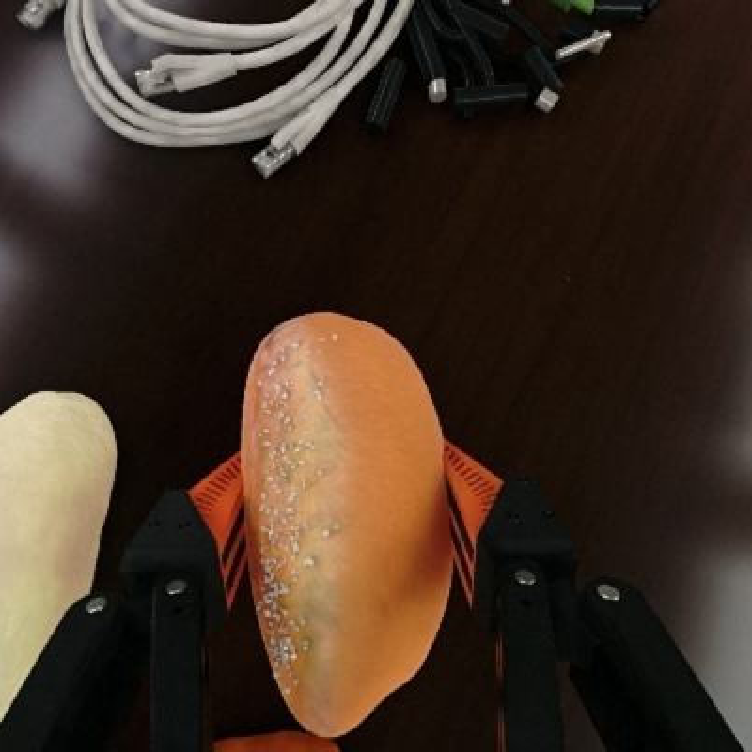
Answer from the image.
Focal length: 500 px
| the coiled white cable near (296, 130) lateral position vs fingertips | Left 2.6 cm. |
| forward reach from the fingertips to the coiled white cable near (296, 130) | 10.6 cm. |
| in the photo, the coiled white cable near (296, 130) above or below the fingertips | Above. |
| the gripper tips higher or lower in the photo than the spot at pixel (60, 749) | Higher. |
